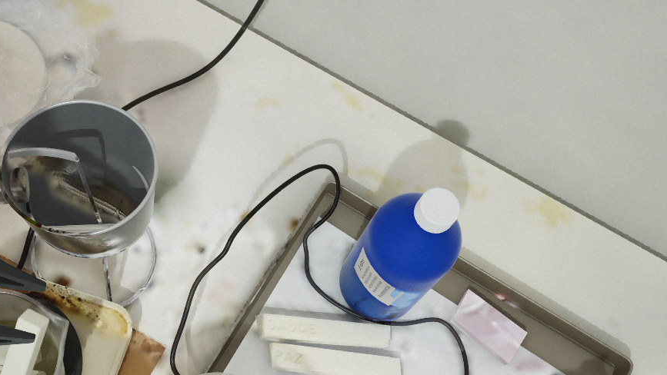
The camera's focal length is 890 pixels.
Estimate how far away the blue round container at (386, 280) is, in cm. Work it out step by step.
Physical size ≈ 8.8 cm
Edge pixels: (363, 231), (432, 286)
Apparent size = √((432 − 363)² + (286 − 231)²) = 88 px
Depth = focal length × physical size ÷ apparent size = 890 × 8.8 ÷ 88 = 89.0 cm
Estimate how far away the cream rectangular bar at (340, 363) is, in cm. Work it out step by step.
Physical size ≈ 14.4 cm
Edge pixels: (270, 355), (400, 371)
Apparent size = √((400 − 270)² + (371 − 355)²) = 131 px
Depth = focal length × physical size ÷ apparent size = 890 × 14.4 ÷ 131 = 97.8 cm
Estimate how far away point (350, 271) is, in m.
0.96
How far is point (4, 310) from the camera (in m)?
0.85
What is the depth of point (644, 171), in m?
1.00
